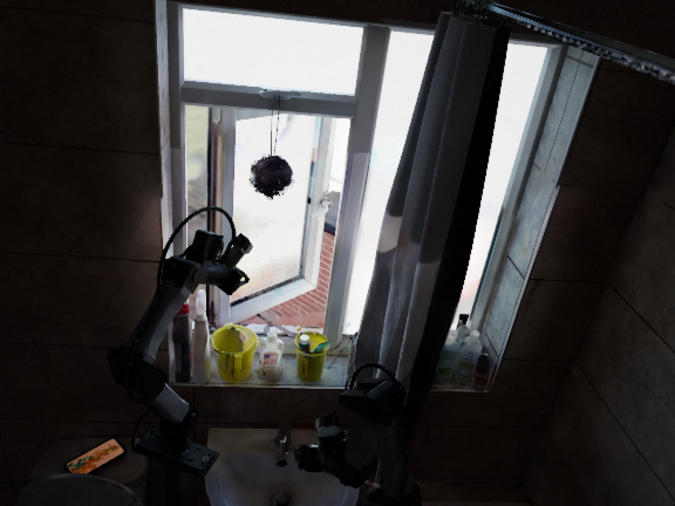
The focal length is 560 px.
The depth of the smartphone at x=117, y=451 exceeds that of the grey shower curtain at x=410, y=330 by 1 foot.
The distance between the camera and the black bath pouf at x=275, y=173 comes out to 5 feet.
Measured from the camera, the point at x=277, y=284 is 7 feet away.
